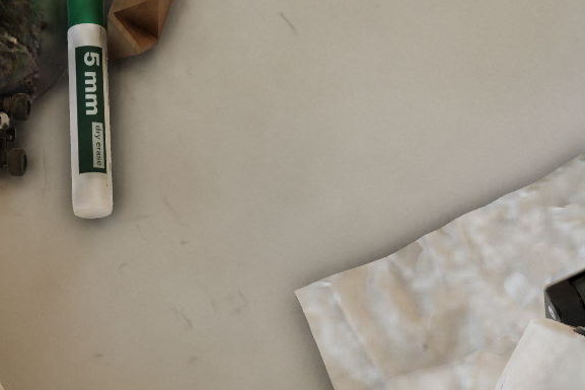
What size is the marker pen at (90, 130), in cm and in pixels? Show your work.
Physical size ≈ 9.2 cm
Edges: (87, 23), (93, 218)
Apparent size = √((93 - 87)² + (218 - 23)²) = 195 px
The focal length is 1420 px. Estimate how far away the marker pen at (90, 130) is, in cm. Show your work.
Depth = focal length · physical size / apparent size = 1420 · 9.2 / 195 = 67.0 cm
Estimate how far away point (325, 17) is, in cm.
66.2
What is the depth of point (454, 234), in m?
0.61
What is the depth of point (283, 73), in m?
0.66
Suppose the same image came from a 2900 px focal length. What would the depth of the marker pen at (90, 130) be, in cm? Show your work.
Depth = focal length · physical size / apparent size = 2900 · 9.2 / 195 = 136.8 cm
